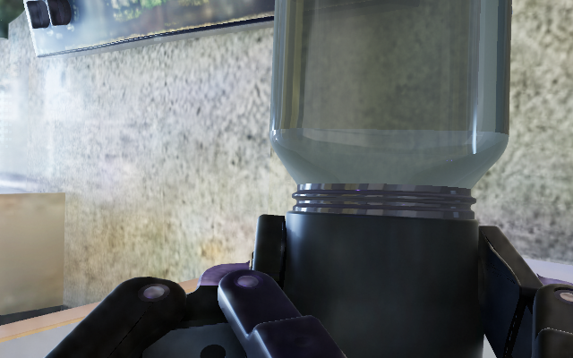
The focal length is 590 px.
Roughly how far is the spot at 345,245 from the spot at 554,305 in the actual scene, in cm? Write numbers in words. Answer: Five centimetres.
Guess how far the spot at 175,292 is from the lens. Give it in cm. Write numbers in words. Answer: Twelve centimetres.
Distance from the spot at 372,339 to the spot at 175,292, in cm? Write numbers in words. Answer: Five centimetres.
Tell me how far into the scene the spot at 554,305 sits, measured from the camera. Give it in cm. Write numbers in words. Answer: Twelve centimetres.
